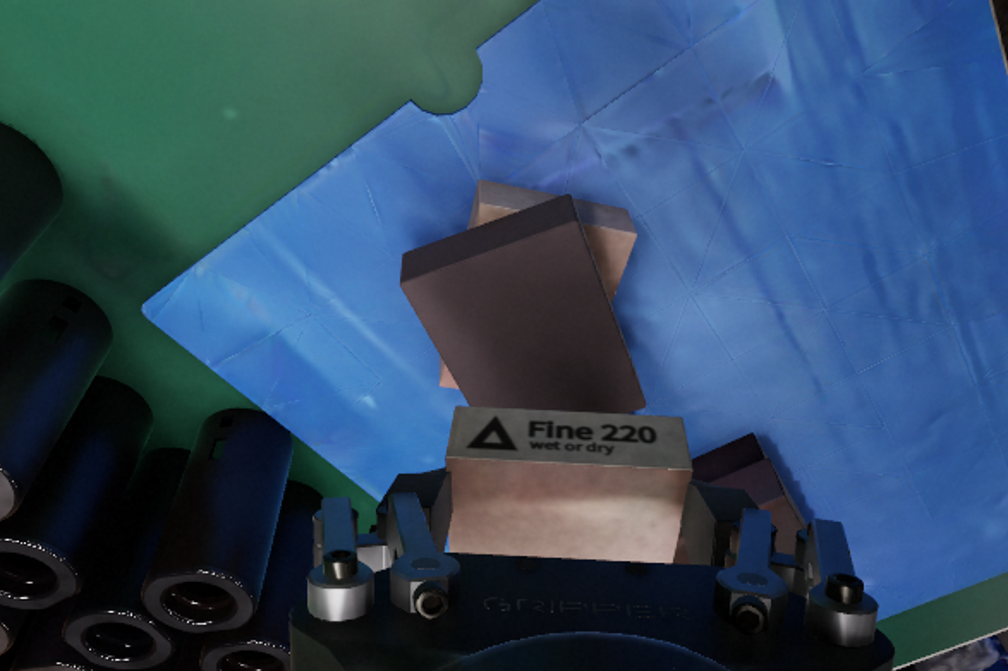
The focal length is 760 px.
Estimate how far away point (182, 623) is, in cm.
34.1
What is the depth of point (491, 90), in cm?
29.8
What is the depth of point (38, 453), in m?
0.30
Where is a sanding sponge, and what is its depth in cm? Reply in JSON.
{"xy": [502, 287], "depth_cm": 30.0}
